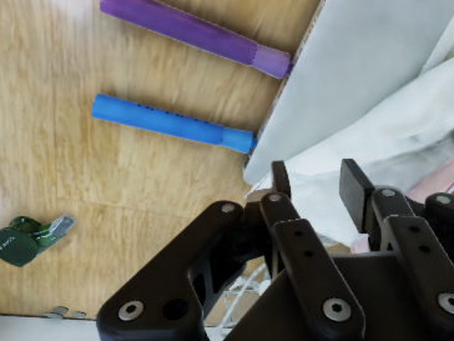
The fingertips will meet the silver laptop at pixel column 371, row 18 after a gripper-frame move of 4.3 cm right, 8.3 cm up and 4.9 cm forward.
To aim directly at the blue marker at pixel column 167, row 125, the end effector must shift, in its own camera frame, up.
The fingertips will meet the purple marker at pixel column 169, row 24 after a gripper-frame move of 7.9 cm left, 7.9 cm up and 4.5 cm forward.
